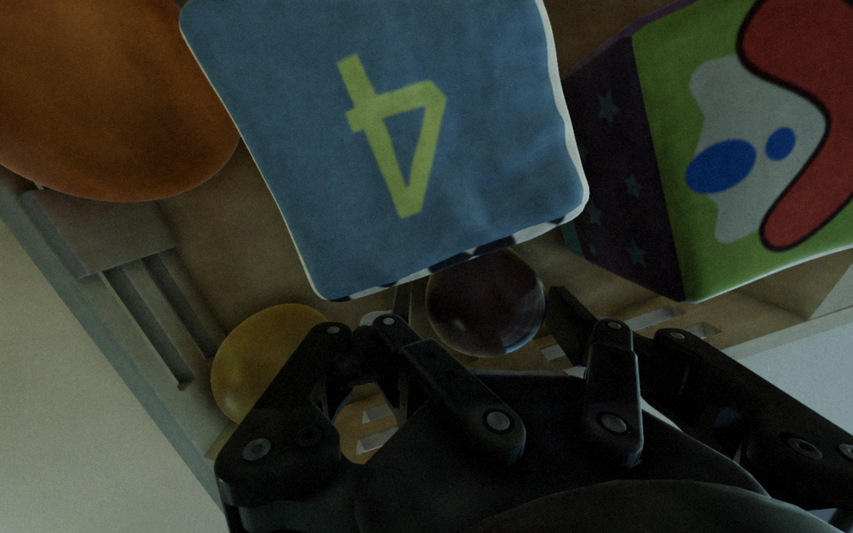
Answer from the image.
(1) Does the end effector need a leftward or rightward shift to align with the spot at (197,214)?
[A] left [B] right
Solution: [A]
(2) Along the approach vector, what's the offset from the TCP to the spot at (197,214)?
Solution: 0.5 cm
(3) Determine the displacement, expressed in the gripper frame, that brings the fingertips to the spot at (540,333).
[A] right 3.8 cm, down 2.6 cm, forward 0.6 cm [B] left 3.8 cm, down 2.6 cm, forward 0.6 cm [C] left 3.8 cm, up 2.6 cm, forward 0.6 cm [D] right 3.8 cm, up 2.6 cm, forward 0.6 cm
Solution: [A]
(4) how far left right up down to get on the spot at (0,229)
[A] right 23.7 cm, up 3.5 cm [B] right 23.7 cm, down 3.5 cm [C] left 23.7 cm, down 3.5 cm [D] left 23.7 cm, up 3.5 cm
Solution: [D]
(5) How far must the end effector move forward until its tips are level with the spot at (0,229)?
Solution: 0.7 cm
